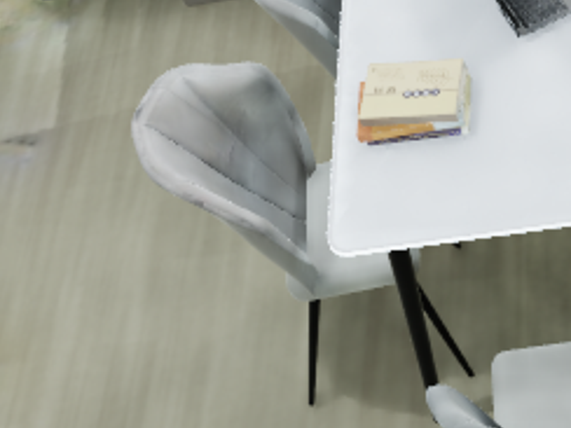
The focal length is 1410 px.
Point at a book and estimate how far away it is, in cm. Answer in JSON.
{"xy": [361, 136], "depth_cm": 286.9}
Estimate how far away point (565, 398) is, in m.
2.731
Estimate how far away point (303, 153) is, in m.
3.227
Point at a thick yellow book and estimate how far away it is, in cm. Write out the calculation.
Position in the image: (431, 94)
Edge pixels: (363, 95), (462, 89)
Apparent size = sqrt((462 - 363)^2 + (95 - 89)^2) = 99 px
True size ≈ 21.0 cm
Distance from the camera = focal length * true size / apparent size = 1410 * 21.0 / 99 = 299.1 cm
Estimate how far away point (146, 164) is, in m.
2.837
